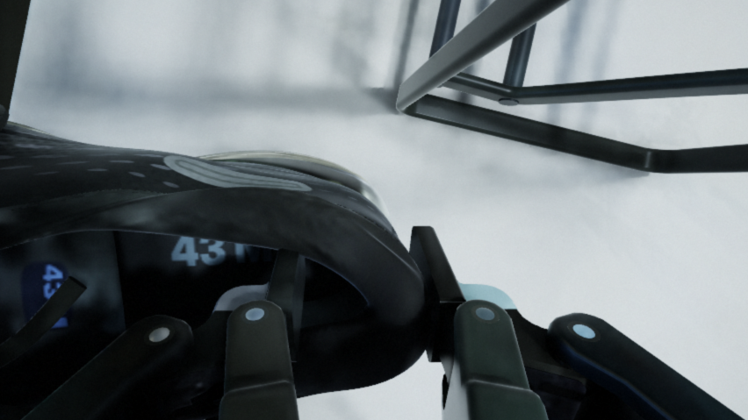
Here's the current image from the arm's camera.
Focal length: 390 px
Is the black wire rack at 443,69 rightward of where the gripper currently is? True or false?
True.

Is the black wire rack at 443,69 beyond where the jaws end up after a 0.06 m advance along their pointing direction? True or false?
False.

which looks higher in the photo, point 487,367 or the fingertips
The fingertips.

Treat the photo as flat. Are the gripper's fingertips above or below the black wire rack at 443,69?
Below.

